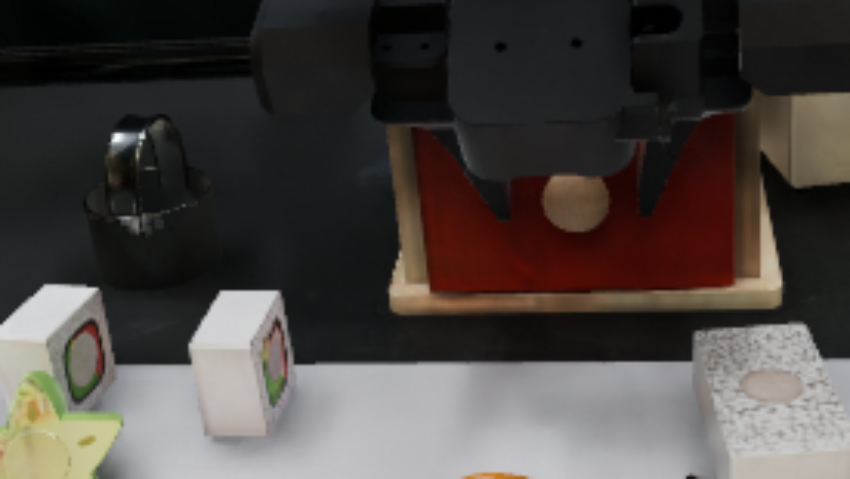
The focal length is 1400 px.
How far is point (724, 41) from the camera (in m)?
0.43
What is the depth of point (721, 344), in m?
0.45
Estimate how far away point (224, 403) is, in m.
0.45
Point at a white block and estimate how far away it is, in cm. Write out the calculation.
Position in the image: (768, 406)
Edge pixels: (701, 423), (846, 413)
Size in pixels = √((846 - 701)² + (423 - 413)²) = 145 px
Physical size ≈ 4.4 cm
Depth = focal length · physical size / size in pixels = 1400 · 4.4 / 145 = 42.5 cm
